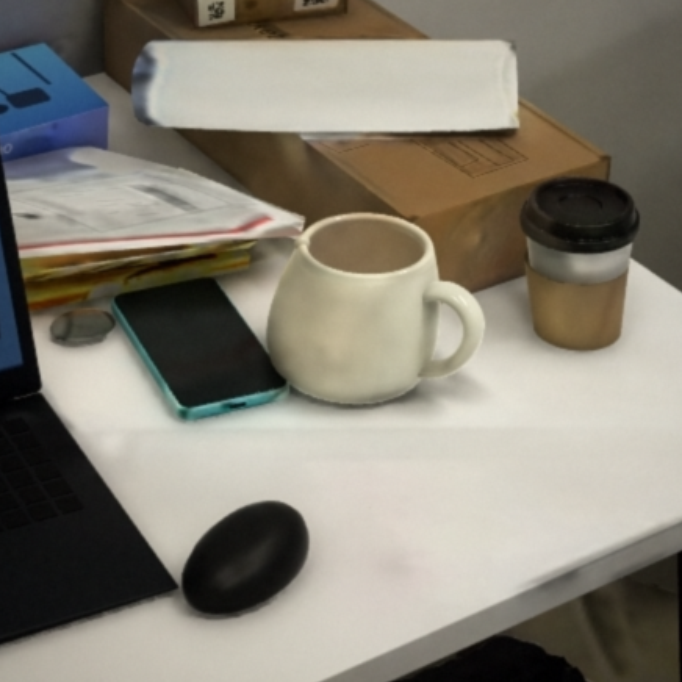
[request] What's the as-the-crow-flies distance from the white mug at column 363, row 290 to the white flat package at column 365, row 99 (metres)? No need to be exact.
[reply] About 0.3m.
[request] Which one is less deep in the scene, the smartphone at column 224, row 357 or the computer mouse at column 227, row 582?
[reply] The computer mouse.
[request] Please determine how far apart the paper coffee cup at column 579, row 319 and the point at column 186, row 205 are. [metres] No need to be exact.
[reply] About 0.3m.
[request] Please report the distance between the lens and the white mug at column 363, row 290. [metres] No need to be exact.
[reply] About 1.6m.
